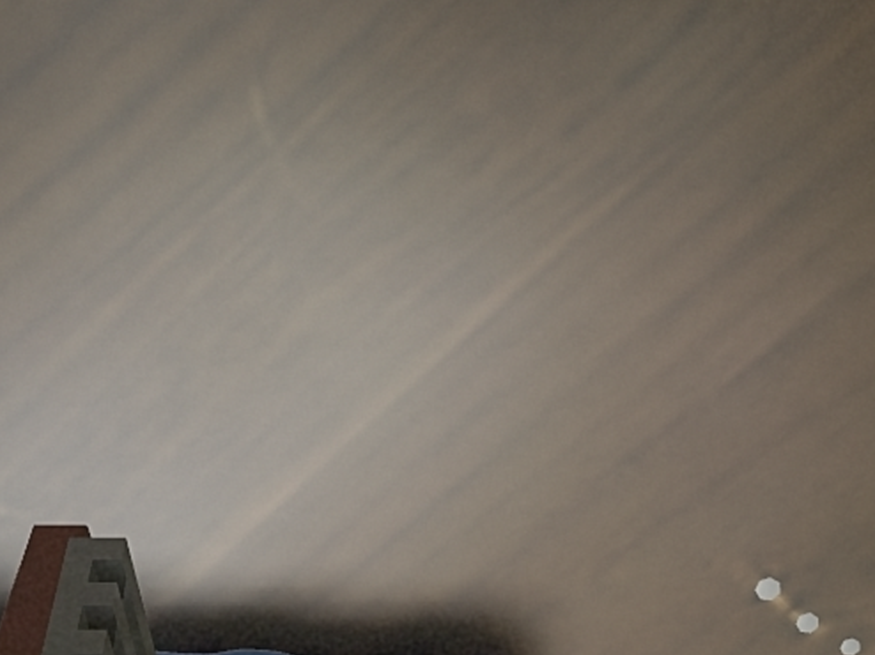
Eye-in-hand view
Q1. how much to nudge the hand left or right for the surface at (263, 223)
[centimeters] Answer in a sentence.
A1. Measured sideways from the fingers, the position of the surface at (263, 223) is 4.2 cm to the left.

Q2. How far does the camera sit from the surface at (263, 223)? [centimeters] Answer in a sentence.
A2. Along the camera's viewing axis, the surface at (263, 223) is 22.7 cm out.

